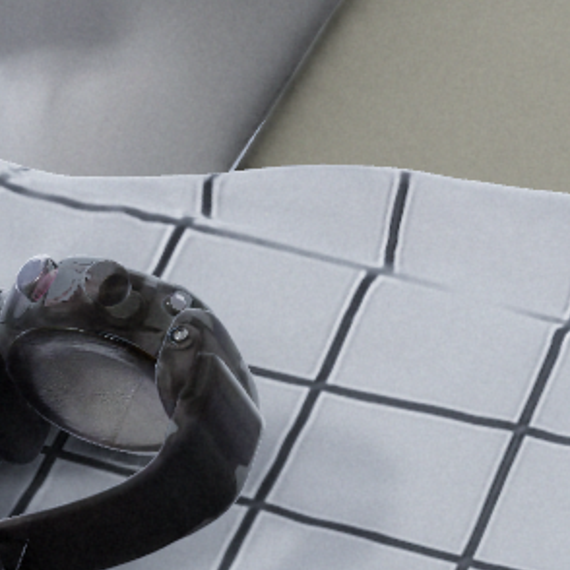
**Work out which of the spot at [28, 154] and the black wristwatch at [144, 340] is closer to the camera. Return JSON.**
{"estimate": "black wristwatch at [144, 340]"}

**Work out which of the spot at [158, 485] and the spot at [76, 214] is closer to the camera. Return JSON.**
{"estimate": "spot at [158, 485]"}

**Work out which of the spot at [138, 301] and the spot at [119, 31] is closer to the camera. Return JSON.**
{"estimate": "spot at [138, 301]"}

**I want to know how far the spot at [456, 417] is from the camera. Answer in cm. No need to be exact. Return JSON.**
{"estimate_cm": 77}

**What's the distance to the spot at [86, 206] from the camera position, in cm? No need to be exact. Return JSON.**
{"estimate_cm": 82}

**Between the spot at [119, 31] and the black wristwatch at [144, 340], how far is it, in cm? No need to be exact. Return JSON.**
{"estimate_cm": 43}

**What's the straight distance from the spot at [76, 214] over to the spot at [456, 417], in cm? No need to be exact. Return JSON.**
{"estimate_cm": 11}

**Work out how far the spot at [138, 301] is from the spot at [28, 154]. Answer in cm. No need to be exact. Return JSON.**
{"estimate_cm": 35}

